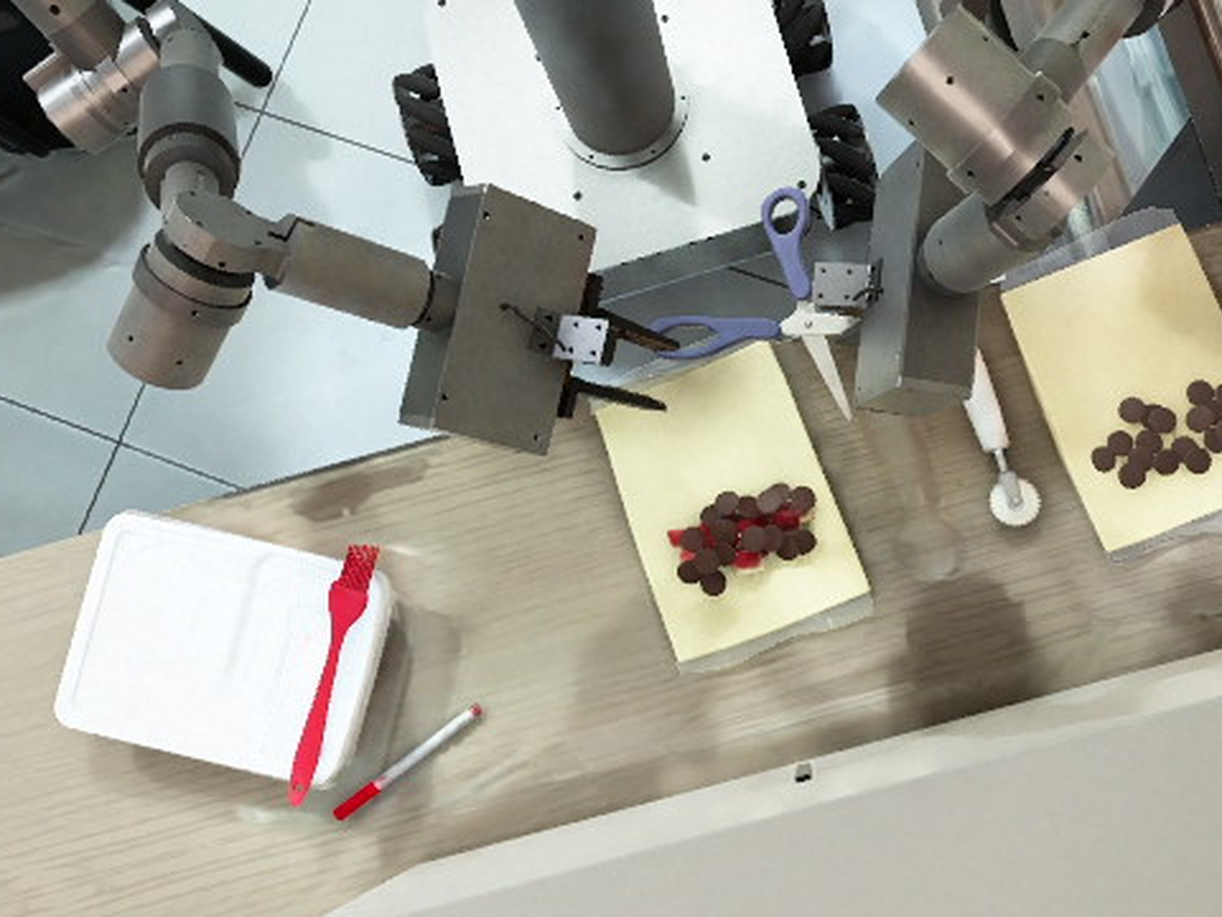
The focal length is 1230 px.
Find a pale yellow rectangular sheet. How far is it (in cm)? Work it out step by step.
Location: (686, 469)
Edges: (634, 534), (819, 467)
Apparent size = sqrt((819 - 634)^2 + (534 - 467)^2) = 197 px
True size ≈ 16.3 cm
Distance from the camera = focal length * true size / apparent size = 1230 * 16.3 / 197 = 101.8 cm
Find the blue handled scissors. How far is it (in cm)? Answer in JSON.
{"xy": [793, 263], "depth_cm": 86.4}
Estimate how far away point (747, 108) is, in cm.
172.7
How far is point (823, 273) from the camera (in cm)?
76.0
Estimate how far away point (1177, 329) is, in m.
1.017
